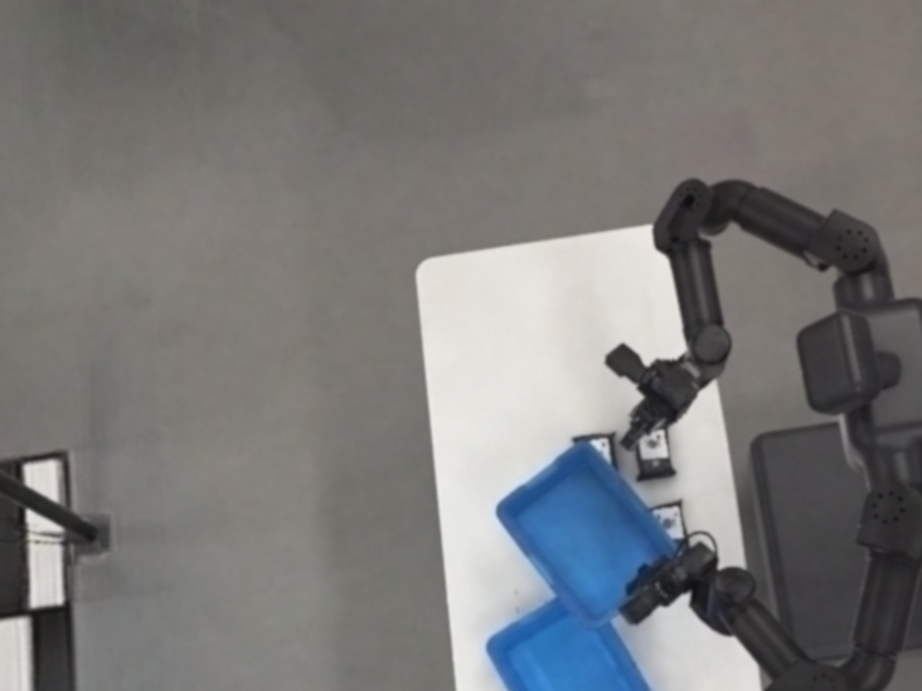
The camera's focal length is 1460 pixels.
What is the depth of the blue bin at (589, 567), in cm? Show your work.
True size ≈ 24.2 cm
Edges: (539, 573), (637, 495)
Size in pixels = √((637 - 539)² + (573 - 495)²) = 125 px
Depth = focal length × true size / size in pixels = 1460 × 24.2 / 125 = 282.7 cm
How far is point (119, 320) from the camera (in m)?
4.13
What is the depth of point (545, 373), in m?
3.10
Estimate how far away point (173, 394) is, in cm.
404.7
